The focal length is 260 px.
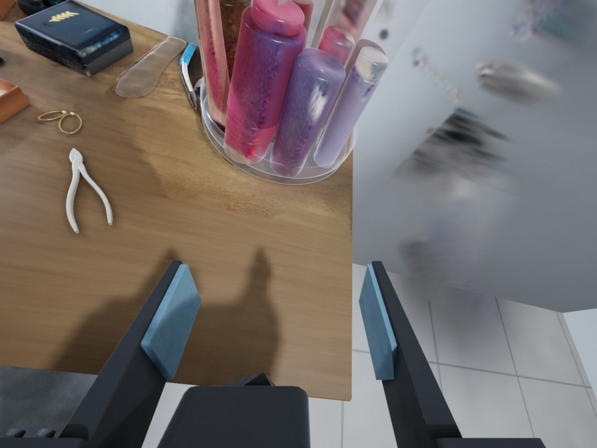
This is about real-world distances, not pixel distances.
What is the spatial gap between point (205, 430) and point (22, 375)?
62.5 centimetres

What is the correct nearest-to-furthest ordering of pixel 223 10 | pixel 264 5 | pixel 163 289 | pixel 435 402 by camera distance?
pixel 435 402, pixel 163 289, pixel 264 5, pixel 223 10

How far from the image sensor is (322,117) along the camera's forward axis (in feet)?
0.796

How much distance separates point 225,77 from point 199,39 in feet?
0.176

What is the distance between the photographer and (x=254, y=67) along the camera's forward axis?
0.686 ft

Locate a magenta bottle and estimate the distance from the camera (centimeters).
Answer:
[252,109], 24.2 centimeters

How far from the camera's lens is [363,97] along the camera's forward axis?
0.246 meters

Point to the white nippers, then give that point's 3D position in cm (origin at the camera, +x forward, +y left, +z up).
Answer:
(78, 163), at (26.4, 22.8, 6.3)

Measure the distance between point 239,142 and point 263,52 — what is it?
103 mm

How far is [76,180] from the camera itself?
0.841 ft

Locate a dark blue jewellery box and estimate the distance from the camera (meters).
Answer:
(42, 34), 0.295 meters

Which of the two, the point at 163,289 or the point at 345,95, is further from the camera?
the point at 345,95

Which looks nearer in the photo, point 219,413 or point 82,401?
point 219,413

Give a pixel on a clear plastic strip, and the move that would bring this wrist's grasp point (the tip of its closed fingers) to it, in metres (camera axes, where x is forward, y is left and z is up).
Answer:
(143, 81), offset (0.217, 0.198, 0.221)

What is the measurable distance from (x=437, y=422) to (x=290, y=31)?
238mm

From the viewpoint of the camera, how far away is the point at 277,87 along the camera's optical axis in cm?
22.6

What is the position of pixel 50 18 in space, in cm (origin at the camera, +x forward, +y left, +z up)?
(30.6, 29.8, 24.7)

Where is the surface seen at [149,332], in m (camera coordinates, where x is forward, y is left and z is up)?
(0.091, 0.053, -0.039)

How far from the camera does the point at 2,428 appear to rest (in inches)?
15.41

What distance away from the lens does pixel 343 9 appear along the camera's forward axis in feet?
0.801

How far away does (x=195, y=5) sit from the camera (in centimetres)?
24.1
